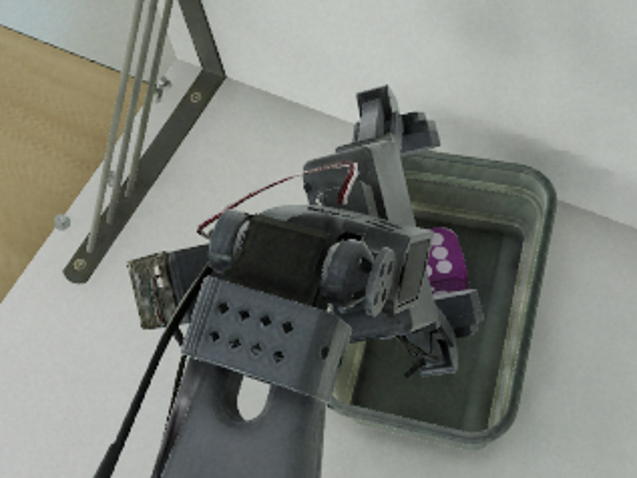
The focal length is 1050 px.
Operator: Estimate how far from the lens the surface at [246, 217] is. Give it in m. Just the number.
Robot: 0.379
Operator: What's the depth of the surface at [175, 153] in this frame (m)? Just the number.
Robot: 0.736
Operator: In this picture, how far from the camera is the surface at [477, 464] (m)? Just the number.
Robot: 0.607
Operator: If you measured straight from the surface at [79, 372] to the surface at [477, 464] with a ruler, what would you get (m)? Just the number.
Robot: 0.251
Operator: Which has the lower depth value, the surface at [79, 372] or the surface at [258, 438]?
Robot: surface at [258, 438]
Operator: Work out how far the surface at [258, 438] is from the surface at [1, 446]. Give it in m. Just the number.
Robot: 0.343
Operator: depth from camera for the surface at [1, 446]
Give it in m. Just the number.
Robot: 0.646
Operator: i need the depth for the surface at [203, 159]
Give it in m. Just the number.
Robot: 0.731
